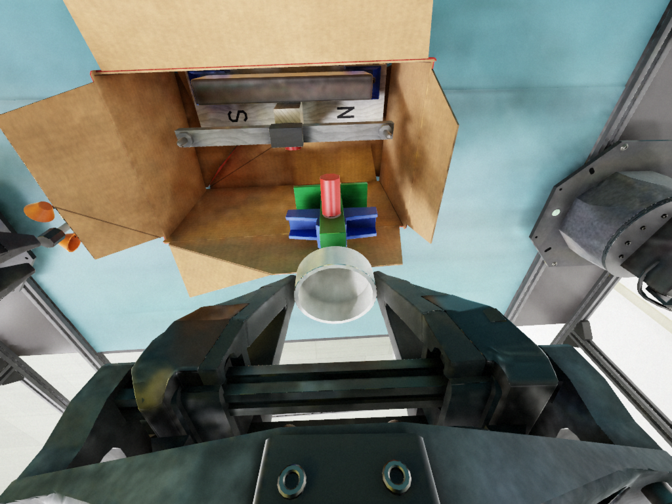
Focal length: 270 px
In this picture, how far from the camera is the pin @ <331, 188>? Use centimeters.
17.9 cm
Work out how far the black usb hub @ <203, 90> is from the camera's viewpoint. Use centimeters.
24.4 cm
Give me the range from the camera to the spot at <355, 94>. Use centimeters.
25.4 cm
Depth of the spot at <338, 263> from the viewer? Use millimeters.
139 mm
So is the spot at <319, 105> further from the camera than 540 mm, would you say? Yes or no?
no
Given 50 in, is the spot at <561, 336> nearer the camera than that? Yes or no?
yes
